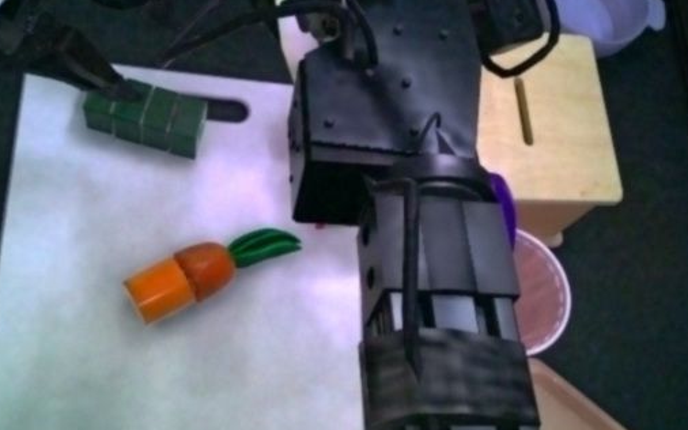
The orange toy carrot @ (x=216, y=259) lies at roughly five hundred seventy-six millimetres from the camera.
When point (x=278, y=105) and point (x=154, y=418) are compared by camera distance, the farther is point (x=278, y=105).
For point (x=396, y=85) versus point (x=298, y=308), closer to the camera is point (x=396, y=85).
